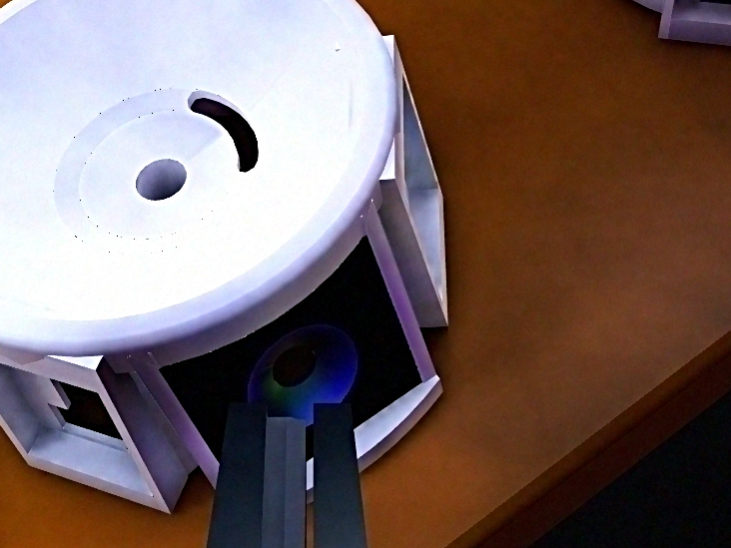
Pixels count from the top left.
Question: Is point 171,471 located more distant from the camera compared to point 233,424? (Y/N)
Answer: Y

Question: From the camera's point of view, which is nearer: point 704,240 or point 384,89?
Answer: point 384,89

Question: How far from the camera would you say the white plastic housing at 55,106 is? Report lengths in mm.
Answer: 201

